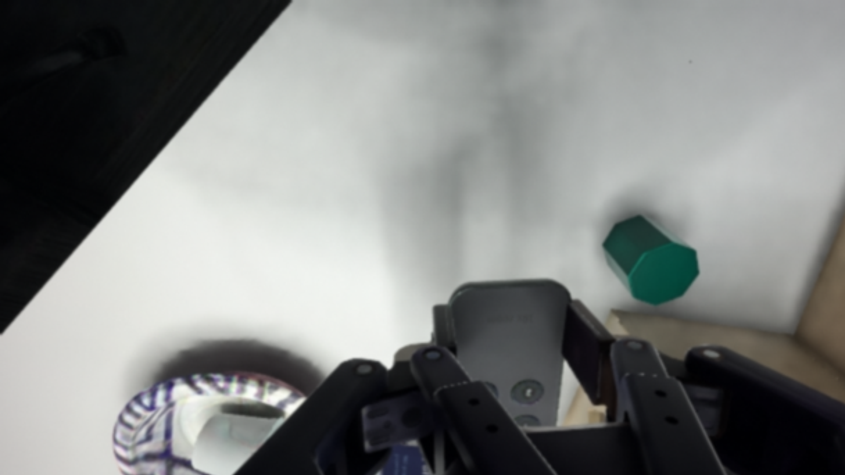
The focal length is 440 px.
**Which way is the green block at [656, 252] from the fingertips, left or right, and how far?**
0.093 meters right or so.

**Quick check: fingertips to the green block at [656, 252], along the approach axis, how far?**
0.065 meters along the approach axis.

